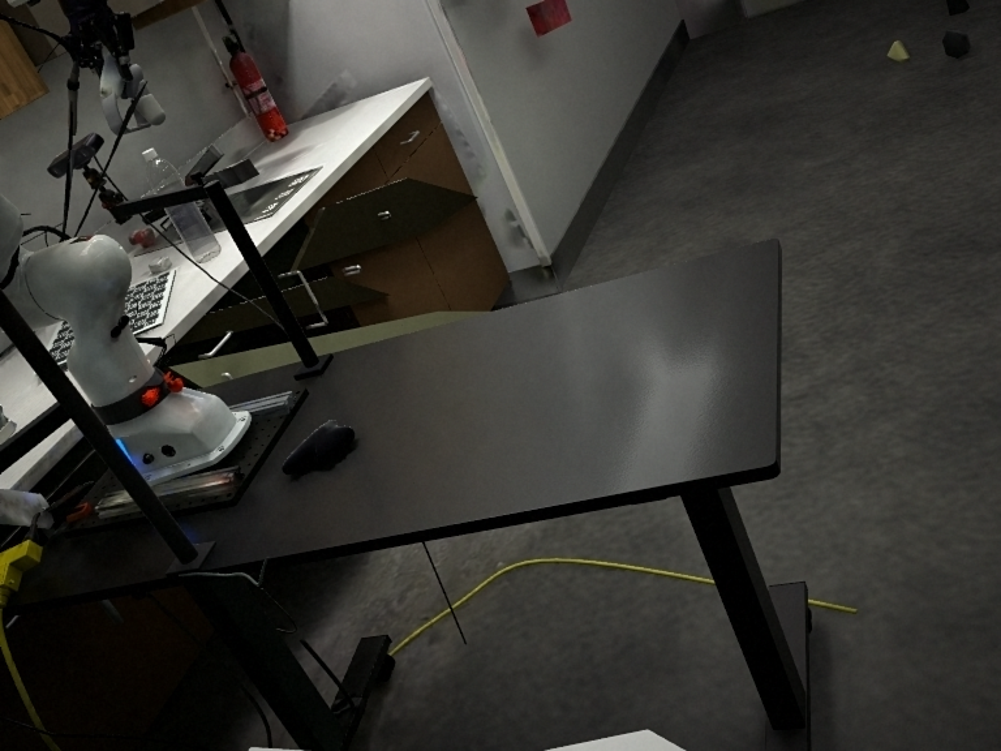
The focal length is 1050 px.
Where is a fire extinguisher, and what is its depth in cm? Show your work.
Pixel: (241, 68)
Edges: (224, 36), (278, 139)
Apparent size = sqrt((278 - 224)^2 + (139 - 36)^2) = 116 px
Physical size ≈ 36.1 cm
Distance from the camera = focal length * physical size / apparent size = 1050 * 36.1 / 116 = 326.8 cm
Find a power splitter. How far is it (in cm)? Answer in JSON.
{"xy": [11, 582], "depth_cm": 161.0}
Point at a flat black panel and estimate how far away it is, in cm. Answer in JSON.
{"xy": [254, 207], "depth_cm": 283.6}
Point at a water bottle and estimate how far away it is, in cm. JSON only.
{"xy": [190, 235], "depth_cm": 253.2}
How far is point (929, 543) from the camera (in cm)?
206.8
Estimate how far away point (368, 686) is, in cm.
225.1
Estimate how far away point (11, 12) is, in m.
2.32
